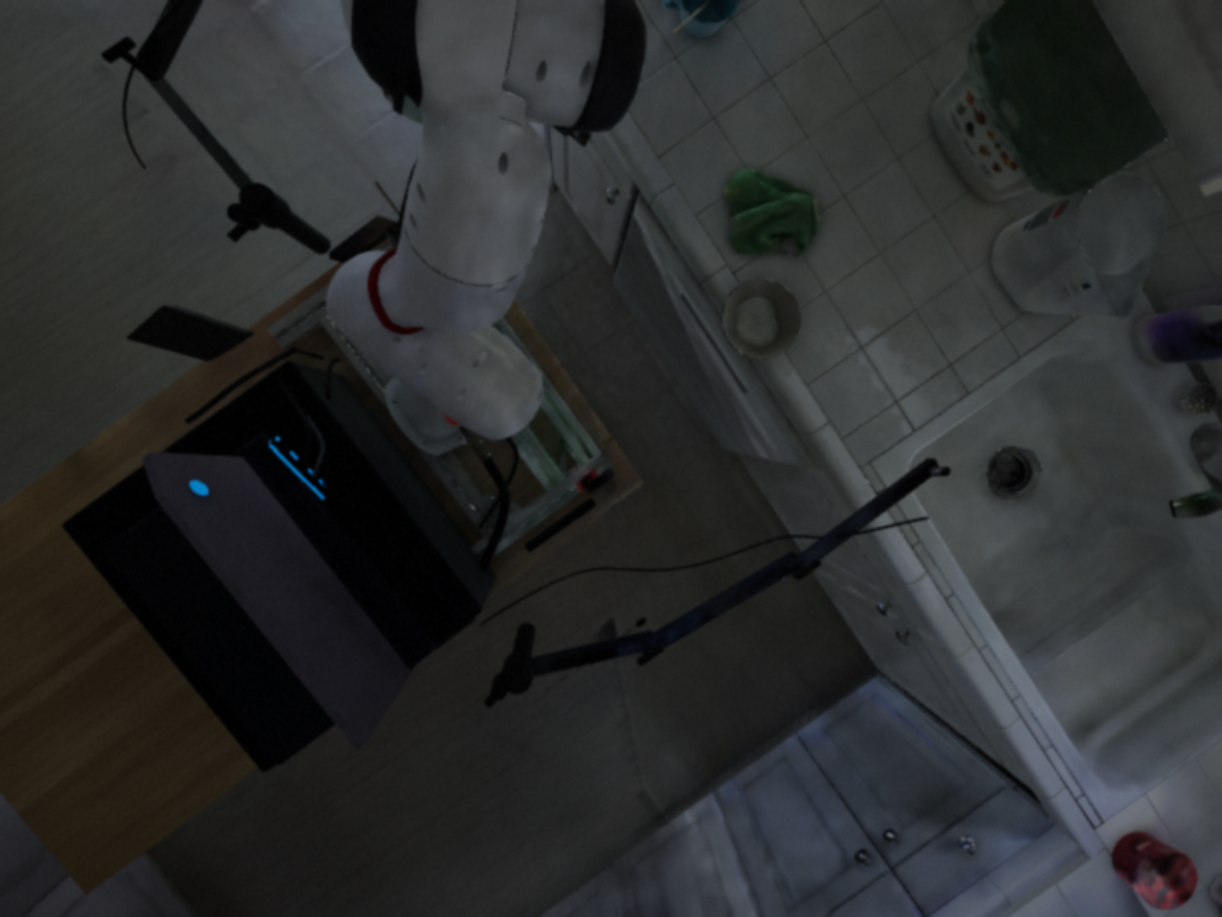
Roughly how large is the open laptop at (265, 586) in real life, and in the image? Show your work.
Actual size ~ 36.2 cm
Edges: (156, 452), (377, 724)
Size in pixels = sqrt((377 - 156)**2 + (724 - 452)**2) = 350 px
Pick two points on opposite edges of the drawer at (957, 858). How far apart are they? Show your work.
Actual size ~ 30.2 cm
Edges: (910, 893), (1032, 805)
Size in pixels = sqrt((1032 - 910)**2 + (893 - 805)**2) = 150 px
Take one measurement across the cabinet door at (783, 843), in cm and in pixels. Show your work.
Actual size ~ 29.7 cm
Edges: (744, 871), (843, 802)
Size in pixels = sqrt((843 - 744)**2 + (871 - 802)**2) = 121 px
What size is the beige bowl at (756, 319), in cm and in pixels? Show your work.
Actual size ~ 12.1 cm
Edges: (733, 347), (788, 291)
Size in pixels = sqrt((788 - 733)**2 + (347 - 291)**2) = 78 px
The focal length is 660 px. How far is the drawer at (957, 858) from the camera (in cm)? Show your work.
Depth = focal length * actual size / size in pixels = 660 * 30.2 / 150 = 132.9 cm
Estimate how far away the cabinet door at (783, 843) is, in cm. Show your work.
Depth = focal length * actual size / size in pixels = 660 * 29.7 / 121 = 162.0 cm
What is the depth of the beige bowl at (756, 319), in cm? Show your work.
Depth = focal length * actual size / size in pixels = 660 * 12.1 / 78 = 102.4 cm
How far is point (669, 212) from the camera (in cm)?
108.5
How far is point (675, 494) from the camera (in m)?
2.043
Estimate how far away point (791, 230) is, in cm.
107.7
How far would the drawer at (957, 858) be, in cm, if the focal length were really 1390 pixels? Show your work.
Depth = focal length * actual size / size in pixels = 1390 * 30.2 / 150 = 279.9 cm
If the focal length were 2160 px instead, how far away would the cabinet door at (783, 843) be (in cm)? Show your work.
Depth = focal length * actual size / size in pixels = 2160 * 29.7 / 121 = 530.2 cm
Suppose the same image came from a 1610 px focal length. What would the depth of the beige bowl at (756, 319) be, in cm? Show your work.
Depth = focal length * actual size / size in pixels = 1610 * 12.1 / 78 = 249.8 cm
